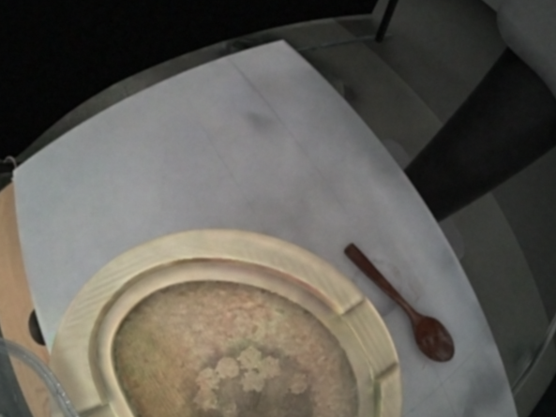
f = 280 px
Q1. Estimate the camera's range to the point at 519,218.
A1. 118.6 centimetres

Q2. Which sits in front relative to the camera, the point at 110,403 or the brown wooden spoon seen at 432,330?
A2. The point at 110,403

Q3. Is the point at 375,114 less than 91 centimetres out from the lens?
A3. No

